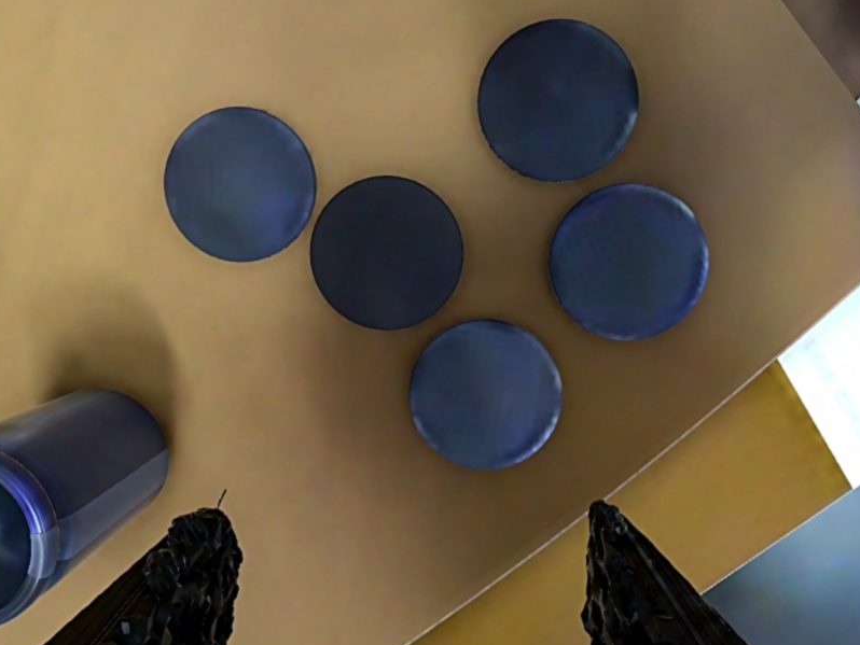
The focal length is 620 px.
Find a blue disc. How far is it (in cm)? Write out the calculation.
Position in the image: (473, 419)
Edges: (431, 340), (538, 447)
Size in the image = √((538 − 431)² + (447 − 340)²) = 151 px
Real size ≈ 4.0 cm
Distance from the camera = focal length × real size ÷ size in the image = 620 × 4.0 ÷ 151 = 16.4 cm
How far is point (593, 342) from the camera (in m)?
0.161
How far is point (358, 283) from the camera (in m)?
0.161
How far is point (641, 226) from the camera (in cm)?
15.6
